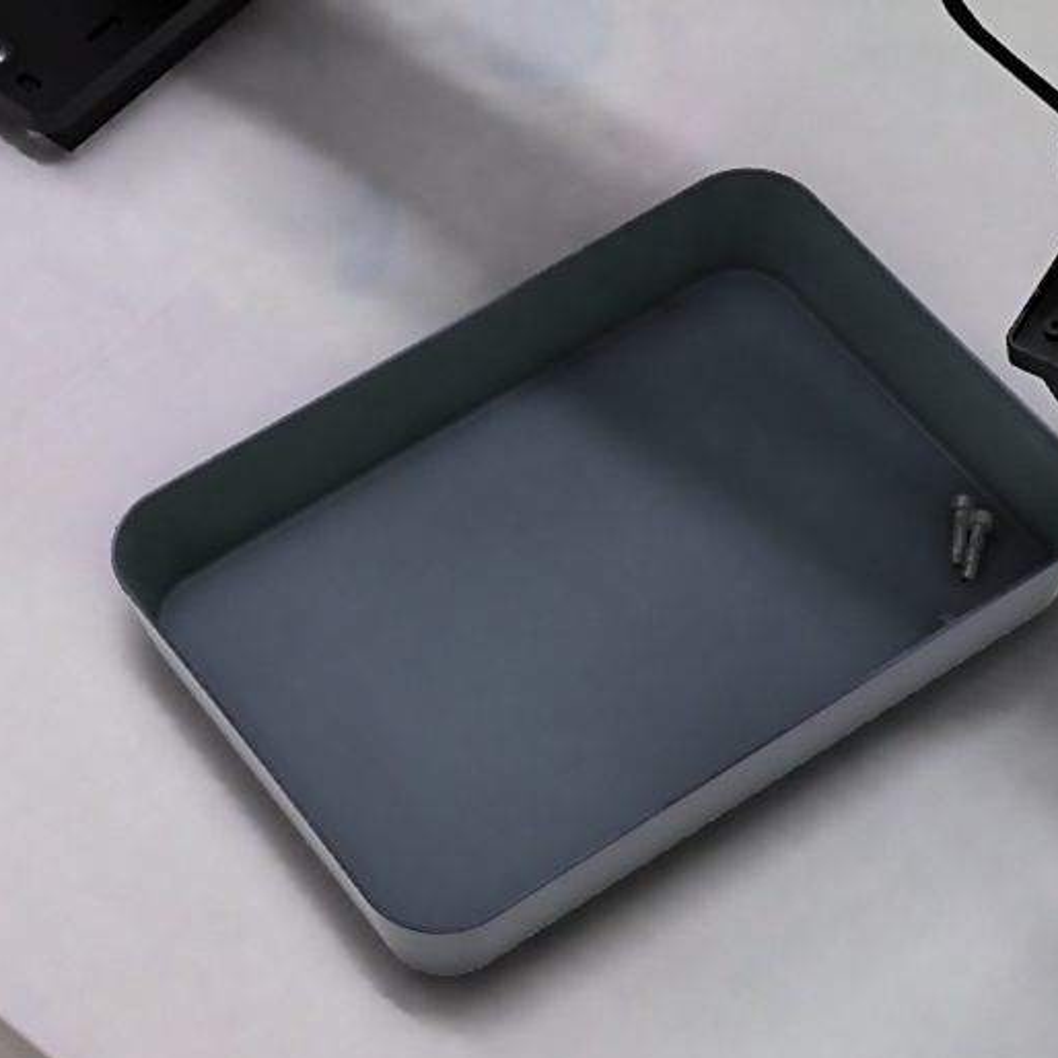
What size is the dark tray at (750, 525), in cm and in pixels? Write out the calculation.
Physical span ≈ 26.3 cm
Edge pixels: (252, 769), (947, 327)
Apparent span = √((947 − 252)² + (769 − 327)²) = 824 px
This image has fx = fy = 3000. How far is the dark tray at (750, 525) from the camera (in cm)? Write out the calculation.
Depth = focal length × physical span ÷ apparent span = 3000 × 26.3 ÷ 824 = 95.8 cm
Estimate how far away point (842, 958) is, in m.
0.879
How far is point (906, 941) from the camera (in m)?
0.882
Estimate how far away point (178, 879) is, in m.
0.899
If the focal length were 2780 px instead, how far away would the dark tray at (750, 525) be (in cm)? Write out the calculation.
Depth = focal length × physical span ÷ apparent span = 2780 × 26.3 ÷ 824 = 88.7 cm
